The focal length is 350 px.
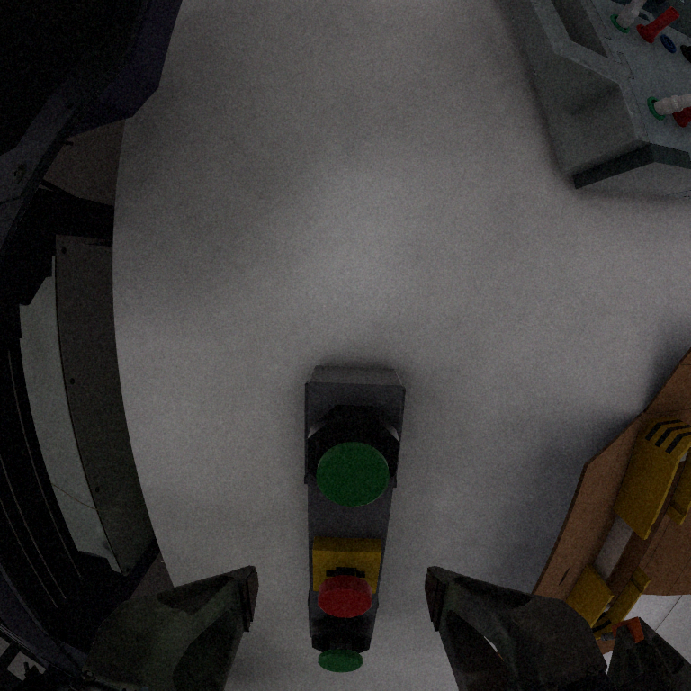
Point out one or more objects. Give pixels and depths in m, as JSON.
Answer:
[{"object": "unfolded cardboard box", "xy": [610, 471], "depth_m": 0.181}, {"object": "stop button", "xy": [346, 588], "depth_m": 0.154}, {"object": "hood", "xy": [638, 512], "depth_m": 0.190}, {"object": "orange bar", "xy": [607, 637], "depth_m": 0.150}]

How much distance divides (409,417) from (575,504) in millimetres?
116

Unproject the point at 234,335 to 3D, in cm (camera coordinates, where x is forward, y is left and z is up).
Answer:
(20.5, 6.8, 0.6)

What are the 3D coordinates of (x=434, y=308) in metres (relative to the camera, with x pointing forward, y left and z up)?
(0.200, -0.052, 0.022)

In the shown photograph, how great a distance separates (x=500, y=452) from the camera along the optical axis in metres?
0.216

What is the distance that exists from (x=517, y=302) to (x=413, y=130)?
0.407 ft

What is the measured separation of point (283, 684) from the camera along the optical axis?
285 mm

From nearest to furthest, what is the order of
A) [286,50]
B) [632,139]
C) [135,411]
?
1. [632,139]
2. [286,50]
3. [135,411]

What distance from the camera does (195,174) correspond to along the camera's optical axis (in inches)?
7.36

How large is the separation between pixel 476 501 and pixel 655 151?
247mm

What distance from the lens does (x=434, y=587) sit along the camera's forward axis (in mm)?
105

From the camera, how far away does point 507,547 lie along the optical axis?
23.3 cm

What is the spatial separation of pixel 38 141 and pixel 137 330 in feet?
0.469

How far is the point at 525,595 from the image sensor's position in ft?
0.242

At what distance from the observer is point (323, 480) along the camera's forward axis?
0.143 metres

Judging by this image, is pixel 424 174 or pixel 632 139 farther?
pixel 424 174

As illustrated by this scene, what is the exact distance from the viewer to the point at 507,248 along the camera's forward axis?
192 millimetres

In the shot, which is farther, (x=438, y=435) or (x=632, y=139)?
(x=438, y=435)
